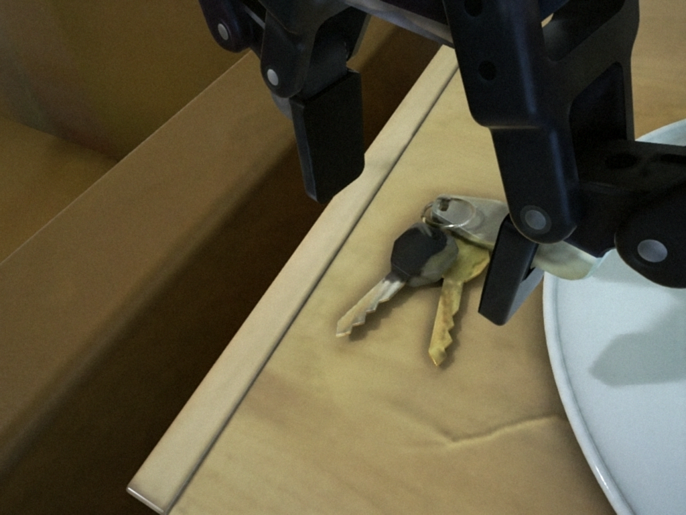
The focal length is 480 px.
Question: How far off is the keys at (460, 259) from whoever took this picture?
Answer: about 20.9 cm

Question: How far off is pixel (678, 305) from whoever took this picture?
Answer: about 18.4 cm

Question: How far off is pixel (568, 454) from whoever took this picture?
Answer: about 16.3 cm

Question: How far off is pixel (140, 241) from whoever took this picture?
Answer: about 28.6 cm

Question: How far off is pixel (39, 11) from whoever took this picture?
Answer: about 63.1 cm

